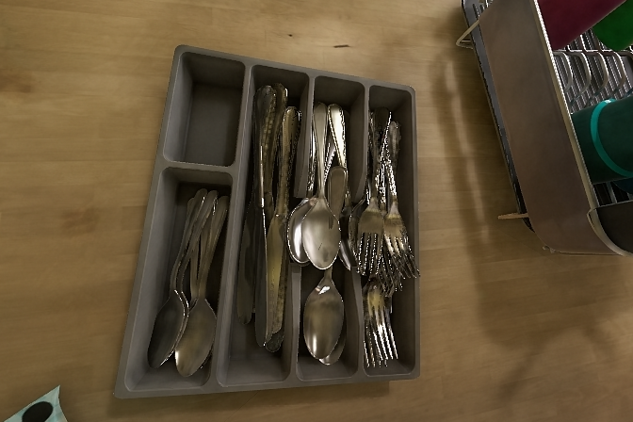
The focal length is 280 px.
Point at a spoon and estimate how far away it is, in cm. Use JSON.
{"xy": [312, 221], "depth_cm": 29.9}
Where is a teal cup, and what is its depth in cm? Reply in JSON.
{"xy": [608, 132], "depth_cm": 27.1}
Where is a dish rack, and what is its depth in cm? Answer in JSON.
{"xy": [543, 172], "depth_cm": 29.2}
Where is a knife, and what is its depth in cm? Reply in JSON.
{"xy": [245, 281], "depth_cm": 28.1}
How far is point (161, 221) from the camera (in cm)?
25.7
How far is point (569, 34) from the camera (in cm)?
35.2
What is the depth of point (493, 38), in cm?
33.2
